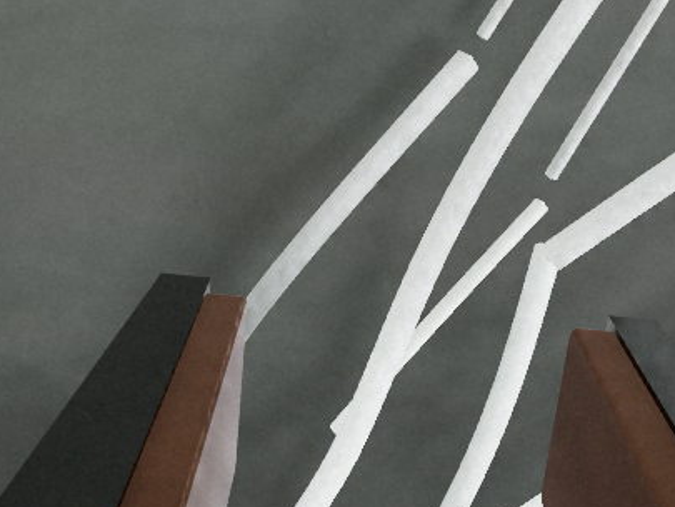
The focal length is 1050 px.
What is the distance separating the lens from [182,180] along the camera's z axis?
0.167 m

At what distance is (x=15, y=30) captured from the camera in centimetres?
16.0

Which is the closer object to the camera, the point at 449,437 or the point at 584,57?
the point at 584,57

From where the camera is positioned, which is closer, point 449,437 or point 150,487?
point 150,487

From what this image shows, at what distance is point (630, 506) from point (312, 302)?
11.5 centimetres

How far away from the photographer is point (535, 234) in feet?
0.551

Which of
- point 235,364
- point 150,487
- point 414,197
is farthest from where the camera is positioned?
point 414,197

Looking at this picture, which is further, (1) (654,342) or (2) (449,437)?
(2) (449,437)

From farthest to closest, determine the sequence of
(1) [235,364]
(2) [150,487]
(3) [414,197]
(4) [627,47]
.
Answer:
(3) [414,197], (4) [627,47], (1) [235,364], (2) [150,487]

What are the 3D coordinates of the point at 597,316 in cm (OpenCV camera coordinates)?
(4.2, 1.0, 17.2)

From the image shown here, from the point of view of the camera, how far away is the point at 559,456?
3.09 inches

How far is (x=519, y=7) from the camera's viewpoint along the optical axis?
0.157 meters

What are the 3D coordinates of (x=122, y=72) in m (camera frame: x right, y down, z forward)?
(-0.033, -0.028, 0.161)

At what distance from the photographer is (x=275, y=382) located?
177 millimetres

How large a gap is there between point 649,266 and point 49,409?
0.337 feet

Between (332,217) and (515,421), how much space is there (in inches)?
1.98

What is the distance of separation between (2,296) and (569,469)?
12.2cm

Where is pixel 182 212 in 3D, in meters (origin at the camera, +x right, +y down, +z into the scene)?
(-0.025, -0.007, 0.168)

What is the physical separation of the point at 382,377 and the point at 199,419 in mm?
83

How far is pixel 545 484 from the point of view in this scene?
8.2 cm

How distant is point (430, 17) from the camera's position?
0.158 m

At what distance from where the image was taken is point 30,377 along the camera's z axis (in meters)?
0.178

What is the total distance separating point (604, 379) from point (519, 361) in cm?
7.8
